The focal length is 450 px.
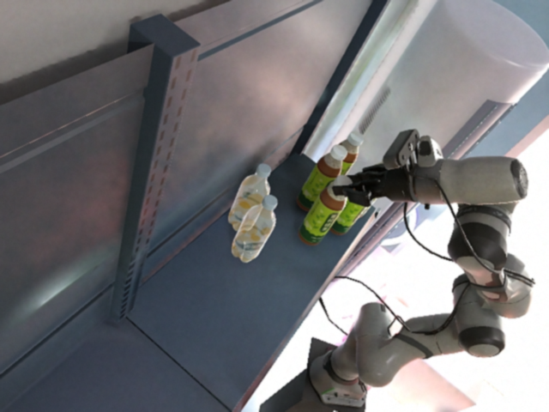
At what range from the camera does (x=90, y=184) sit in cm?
48.9

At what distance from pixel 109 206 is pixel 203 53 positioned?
0.725ft

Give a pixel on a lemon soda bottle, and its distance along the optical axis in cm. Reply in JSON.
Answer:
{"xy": [251, 241], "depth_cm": 96.6}

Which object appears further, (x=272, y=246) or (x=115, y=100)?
(x=272, y=246)

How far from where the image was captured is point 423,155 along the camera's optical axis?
0.85 m

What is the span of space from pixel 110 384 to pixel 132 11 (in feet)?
2.11

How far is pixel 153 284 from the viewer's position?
3.081 feet

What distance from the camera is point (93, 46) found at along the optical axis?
428mm

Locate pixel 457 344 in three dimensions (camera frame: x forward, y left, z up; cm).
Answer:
(118.3, -48.3, -36.5)

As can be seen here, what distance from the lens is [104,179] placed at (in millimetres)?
506

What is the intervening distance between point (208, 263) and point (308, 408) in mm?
1007

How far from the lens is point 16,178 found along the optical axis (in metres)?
0.38

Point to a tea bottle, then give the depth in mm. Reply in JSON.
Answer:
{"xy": [321, 218], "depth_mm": 1032}

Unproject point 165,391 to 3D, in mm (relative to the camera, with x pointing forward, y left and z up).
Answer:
(823, 199, -341)

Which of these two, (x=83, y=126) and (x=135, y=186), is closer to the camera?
(x=83, y=126)

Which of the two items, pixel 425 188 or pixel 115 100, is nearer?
pixel 115 100

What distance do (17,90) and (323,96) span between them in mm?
887

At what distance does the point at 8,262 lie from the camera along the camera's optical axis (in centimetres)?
45.7

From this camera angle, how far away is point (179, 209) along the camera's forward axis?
2.778 feet
